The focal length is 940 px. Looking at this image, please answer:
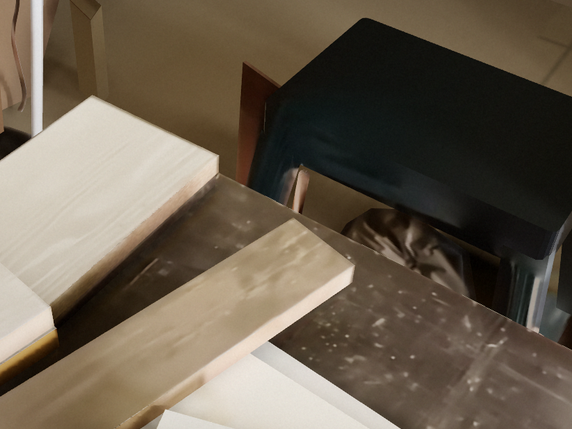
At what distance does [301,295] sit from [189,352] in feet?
0.272

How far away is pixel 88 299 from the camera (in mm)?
646

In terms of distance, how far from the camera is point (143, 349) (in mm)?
554

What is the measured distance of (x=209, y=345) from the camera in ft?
1.836

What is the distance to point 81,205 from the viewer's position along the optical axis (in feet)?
2.187

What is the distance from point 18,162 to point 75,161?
0.138 feet

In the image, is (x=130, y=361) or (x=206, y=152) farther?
(x=206, y=152)

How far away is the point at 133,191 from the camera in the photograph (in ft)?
2.233

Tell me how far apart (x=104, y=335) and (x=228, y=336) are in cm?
7.4

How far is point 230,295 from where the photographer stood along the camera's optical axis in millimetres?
590

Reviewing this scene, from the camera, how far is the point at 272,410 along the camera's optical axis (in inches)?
21.65

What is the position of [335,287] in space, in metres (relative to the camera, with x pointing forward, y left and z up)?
(0.614, -0.032, -0.048)

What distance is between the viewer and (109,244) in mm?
641

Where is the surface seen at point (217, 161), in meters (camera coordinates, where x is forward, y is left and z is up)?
(0.718, 0.053, 0.040)

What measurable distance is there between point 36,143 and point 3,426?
0.268 m

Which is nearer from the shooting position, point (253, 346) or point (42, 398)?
point (42, 398)

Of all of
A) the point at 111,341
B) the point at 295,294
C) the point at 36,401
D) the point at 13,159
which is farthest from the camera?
the point at 13,159
